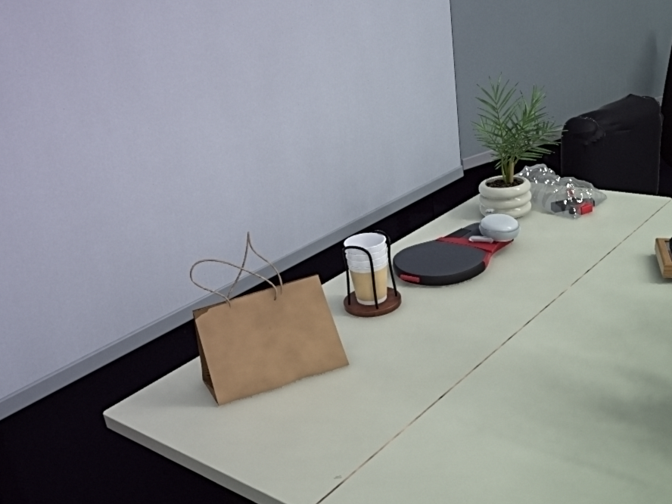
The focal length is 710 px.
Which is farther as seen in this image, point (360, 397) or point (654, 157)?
point (654, 157)

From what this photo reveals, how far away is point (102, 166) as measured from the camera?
4.305ft

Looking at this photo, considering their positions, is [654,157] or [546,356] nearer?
[546,356]

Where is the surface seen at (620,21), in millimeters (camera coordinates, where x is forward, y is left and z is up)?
(2380, -939, 761)

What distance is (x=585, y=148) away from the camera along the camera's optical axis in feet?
7.087

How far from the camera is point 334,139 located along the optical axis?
1.755m

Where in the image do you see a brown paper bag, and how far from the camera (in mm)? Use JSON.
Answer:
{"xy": [294, 337], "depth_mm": 1073}

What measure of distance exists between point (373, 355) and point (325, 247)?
0.695 metres

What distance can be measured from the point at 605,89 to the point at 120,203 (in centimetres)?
176.4

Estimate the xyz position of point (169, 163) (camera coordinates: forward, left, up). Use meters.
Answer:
(1.416, 0.334, 0.178)

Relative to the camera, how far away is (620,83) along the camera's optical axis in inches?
96.80

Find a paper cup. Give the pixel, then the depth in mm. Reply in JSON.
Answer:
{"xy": [368, 241], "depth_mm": 1275}

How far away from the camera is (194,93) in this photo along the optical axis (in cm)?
143.1

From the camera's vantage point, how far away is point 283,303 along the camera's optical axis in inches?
41.98

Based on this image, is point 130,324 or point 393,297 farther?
point 130,324

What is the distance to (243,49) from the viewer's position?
4.930 ft

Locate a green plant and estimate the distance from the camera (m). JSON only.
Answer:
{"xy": [496, 191], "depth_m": 1.563}

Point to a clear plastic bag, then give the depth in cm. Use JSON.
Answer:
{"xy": [560, 194], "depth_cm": 157.1}

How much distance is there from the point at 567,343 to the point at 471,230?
0.449 metres

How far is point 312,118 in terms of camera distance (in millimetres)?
1686

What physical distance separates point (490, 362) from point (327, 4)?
0.990 metres
